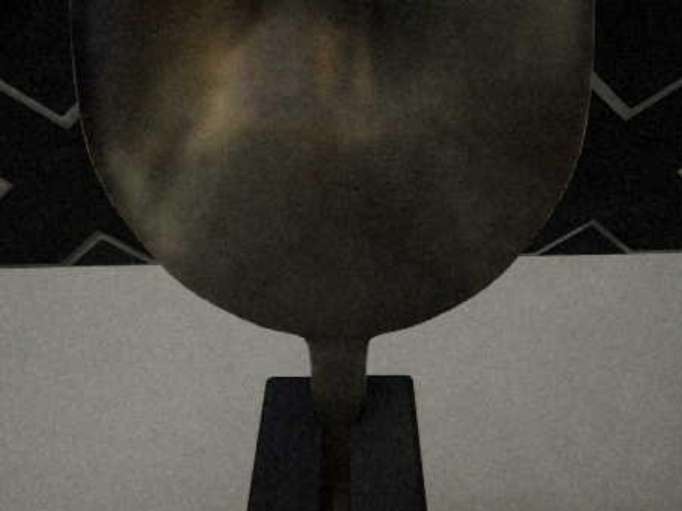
1. What is the depth value of pixel (607, 382)?
Approx. 36.8 cm
2. I want to know how far pixel (379, 469) is from the camera.
Approx. 8.7 cm
3. Can you tell how far pixel (224, 493) is from the camera?
Approx. 33.8 cm
4. So how far away from us is pixel (460, 246) in this picture?
Approx. 8.2 cm
5. For this image, determine the depth of pixel (77, 303).
Approx. 39.4 cm
6. So how far away from us is pixel (519, 207) in this picture?
Approx. 7.6 cm
7. Quick check: how far is pixel (77, 303) from pixel (460, 246)?
Approx. 33.7 cm
